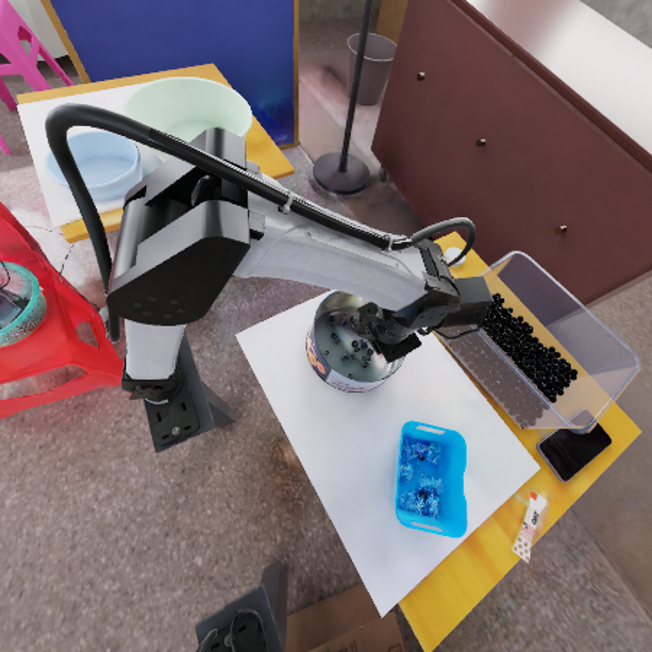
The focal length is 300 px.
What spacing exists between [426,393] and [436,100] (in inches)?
40.81

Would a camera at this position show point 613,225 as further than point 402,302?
Yes

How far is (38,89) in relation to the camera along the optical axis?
1285mm

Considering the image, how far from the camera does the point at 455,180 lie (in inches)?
42.08

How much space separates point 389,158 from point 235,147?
1.41 meters

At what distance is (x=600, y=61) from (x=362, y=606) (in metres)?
1.50

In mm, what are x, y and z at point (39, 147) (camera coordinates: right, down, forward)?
(-760, -477, 802)

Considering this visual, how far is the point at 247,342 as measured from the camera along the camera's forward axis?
1.977ft

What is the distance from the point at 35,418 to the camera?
97.8 cm

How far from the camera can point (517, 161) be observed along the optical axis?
2.767ft

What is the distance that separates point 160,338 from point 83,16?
132.3 cm

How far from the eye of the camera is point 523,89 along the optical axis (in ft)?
2.51

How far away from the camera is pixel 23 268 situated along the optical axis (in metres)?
0.81

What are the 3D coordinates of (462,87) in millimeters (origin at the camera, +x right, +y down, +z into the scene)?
(435, -752, 921)

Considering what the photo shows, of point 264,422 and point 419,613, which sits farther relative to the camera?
point 264,422

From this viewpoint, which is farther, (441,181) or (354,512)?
(441,181)

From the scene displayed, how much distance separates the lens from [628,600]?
35.56 inches
